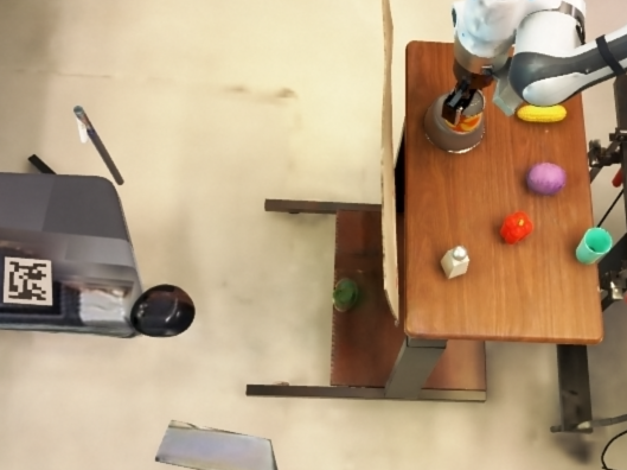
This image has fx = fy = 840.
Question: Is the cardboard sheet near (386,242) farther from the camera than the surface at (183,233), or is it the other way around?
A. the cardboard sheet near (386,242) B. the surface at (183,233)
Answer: B

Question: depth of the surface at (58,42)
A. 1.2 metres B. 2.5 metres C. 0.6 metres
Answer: B

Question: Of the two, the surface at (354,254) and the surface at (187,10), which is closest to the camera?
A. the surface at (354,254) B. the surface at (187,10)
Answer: A

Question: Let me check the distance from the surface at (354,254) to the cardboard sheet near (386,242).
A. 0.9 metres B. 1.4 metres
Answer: A

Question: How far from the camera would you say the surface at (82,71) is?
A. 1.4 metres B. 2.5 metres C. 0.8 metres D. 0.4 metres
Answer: B

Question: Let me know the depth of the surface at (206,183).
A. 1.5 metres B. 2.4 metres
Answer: B

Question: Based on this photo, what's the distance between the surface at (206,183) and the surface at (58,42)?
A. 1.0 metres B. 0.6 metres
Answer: B

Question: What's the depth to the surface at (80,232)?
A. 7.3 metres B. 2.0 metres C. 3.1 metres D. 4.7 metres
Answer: B

